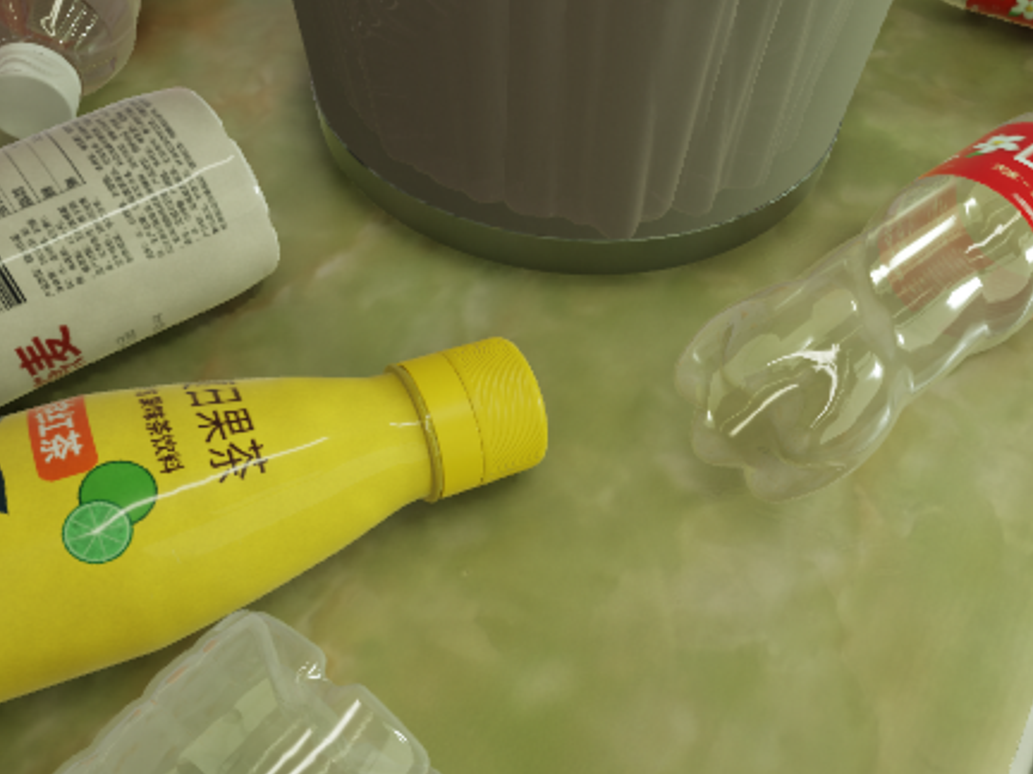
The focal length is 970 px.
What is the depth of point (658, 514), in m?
0.29
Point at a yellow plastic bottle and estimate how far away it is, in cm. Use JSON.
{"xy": [60, 593], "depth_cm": 21.1}
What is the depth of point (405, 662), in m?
0.26
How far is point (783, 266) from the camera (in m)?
0.36
